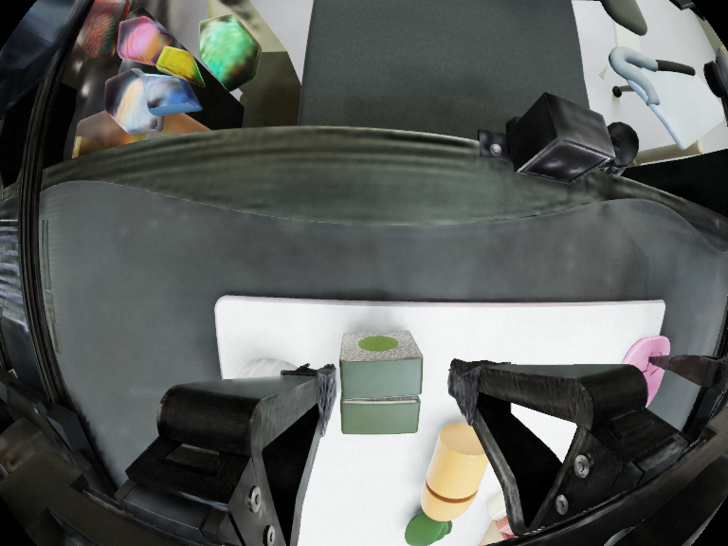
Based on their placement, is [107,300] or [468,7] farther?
[468,7]

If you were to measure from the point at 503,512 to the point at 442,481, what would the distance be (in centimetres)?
10.1

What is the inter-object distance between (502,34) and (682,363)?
1.433ft

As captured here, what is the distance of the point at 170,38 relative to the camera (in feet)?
0.59

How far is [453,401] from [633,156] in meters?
0.21

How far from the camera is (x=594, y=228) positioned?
160mm

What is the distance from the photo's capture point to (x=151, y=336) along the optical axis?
0.547 feet

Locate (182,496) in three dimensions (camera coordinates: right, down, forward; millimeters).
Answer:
(-26, 32, 28)

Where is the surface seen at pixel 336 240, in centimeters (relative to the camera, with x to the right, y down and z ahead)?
(-1.5, -1.8, 15.9)

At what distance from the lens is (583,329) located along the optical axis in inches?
6.49

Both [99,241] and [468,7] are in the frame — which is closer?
[99,241]

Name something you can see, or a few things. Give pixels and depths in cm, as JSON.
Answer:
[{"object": "toy sushi", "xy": [384, 416], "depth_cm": 12.9}]

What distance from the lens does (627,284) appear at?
0.546ft

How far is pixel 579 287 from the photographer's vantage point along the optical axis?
166mm

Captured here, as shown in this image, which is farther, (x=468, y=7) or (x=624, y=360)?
(x=468, y=7)

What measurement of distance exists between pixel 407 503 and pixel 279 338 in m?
0.17

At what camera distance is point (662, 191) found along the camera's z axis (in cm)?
15.6

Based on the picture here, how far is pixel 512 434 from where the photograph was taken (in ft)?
0.25
